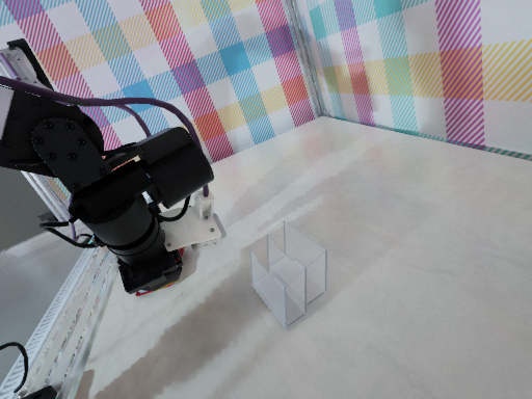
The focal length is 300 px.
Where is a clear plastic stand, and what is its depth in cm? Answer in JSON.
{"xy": [285, 290], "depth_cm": 32.1}
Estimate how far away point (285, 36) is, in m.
1.065
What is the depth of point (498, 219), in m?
0.371
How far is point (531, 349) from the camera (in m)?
0.240
